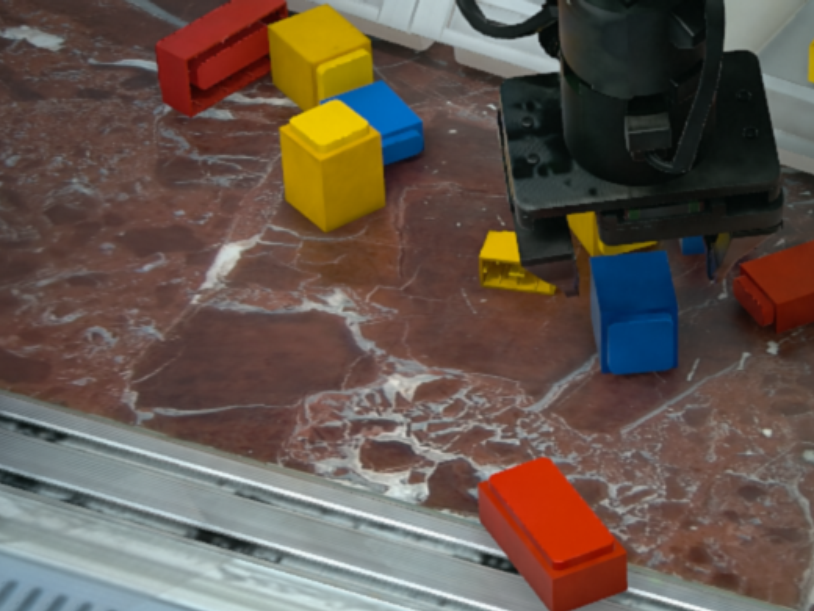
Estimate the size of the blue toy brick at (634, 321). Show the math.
Real size ≈ 5.1 cm
Edges: (629, 253), (639, 372)
Size in pixels = √((639 - 629)² + (372 - 253)²) = 119 px
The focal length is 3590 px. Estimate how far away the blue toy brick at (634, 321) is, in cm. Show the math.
Distance = focal length · real size / size in pixels = 3590 · 5.1 / 119 = 153.9 cm
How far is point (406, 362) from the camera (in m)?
1.485
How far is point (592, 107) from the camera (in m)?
1.334
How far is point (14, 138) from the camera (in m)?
1.625
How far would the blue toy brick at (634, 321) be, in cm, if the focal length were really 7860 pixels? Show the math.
Distance = focal length · real size / size in pixels = 7860 · 5.1 / 119 = 336.9 cm
